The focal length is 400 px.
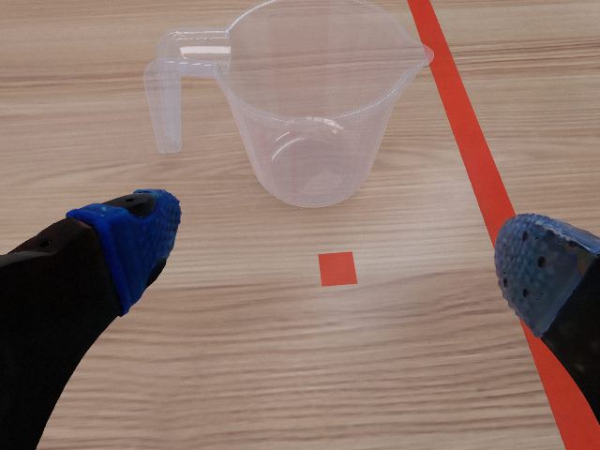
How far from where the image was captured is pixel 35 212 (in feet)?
0.80

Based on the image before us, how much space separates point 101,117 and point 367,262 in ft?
0.70

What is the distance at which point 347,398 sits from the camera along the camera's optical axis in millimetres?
188

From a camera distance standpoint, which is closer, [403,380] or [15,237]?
[403,380]

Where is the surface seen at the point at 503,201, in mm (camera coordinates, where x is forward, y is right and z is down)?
(245, 126, -15)

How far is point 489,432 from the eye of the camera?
181mm

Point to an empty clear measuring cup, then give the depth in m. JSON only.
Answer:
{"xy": [302, 140], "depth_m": 0.173}

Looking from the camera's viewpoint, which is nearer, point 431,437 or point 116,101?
point 431,437

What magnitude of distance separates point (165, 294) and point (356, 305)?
0.10 meters

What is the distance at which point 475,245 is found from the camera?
230mm

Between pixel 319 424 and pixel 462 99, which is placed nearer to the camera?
pixel 319 424

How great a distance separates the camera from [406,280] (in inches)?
8.62

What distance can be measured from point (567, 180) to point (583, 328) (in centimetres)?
20.1

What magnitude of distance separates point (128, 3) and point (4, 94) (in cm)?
13.6

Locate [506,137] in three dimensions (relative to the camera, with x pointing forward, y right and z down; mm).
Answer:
(272, 142, -60)

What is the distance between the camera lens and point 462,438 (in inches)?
7.08

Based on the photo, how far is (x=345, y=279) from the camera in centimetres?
21.9

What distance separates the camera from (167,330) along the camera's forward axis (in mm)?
206
